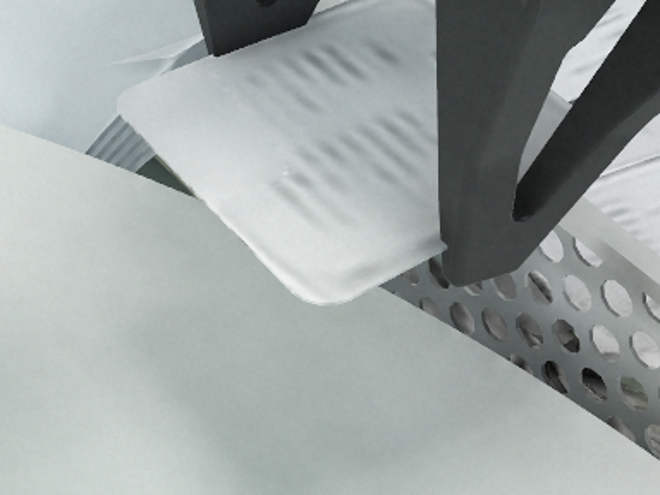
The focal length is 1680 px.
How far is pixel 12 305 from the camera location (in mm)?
348

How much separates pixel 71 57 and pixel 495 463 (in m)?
0.176

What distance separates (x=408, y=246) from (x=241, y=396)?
0.280 ft

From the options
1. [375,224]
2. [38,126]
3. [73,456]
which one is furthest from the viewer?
[38,126]

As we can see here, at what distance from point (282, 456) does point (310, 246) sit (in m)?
0.076

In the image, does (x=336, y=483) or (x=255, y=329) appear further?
(x=255, y=329)

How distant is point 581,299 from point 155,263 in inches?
3.82

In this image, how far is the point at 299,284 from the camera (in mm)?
257

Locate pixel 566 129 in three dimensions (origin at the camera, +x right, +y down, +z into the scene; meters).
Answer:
(0.037, -0.018, 0.264)

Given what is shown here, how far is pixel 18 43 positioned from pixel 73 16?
0.054 ft

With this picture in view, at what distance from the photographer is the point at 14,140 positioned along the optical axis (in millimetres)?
389

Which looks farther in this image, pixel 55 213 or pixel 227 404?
pixel 55 213

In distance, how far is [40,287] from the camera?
1.159 ft

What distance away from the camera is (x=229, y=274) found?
1.201 feet

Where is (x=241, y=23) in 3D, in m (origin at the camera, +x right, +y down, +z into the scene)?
(-0.016, -0.040, 0.303)

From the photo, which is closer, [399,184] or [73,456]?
[399,184]

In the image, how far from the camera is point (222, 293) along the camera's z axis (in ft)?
1.184

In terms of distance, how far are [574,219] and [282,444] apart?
0.248 ft

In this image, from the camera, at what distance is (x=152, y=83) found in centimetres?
29.8

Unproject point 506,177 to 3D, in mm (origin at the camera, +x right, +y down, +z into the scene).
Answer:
(26, -10, 252)

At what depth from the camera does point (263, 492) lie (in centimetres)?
32.0

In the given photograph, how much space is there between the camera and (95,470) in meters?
0.318

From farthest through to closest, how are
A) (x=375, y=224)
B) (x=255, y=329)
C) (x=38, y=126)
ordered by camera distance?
(x=38, y=126), (x=255, y=329), (x=375, y=224)
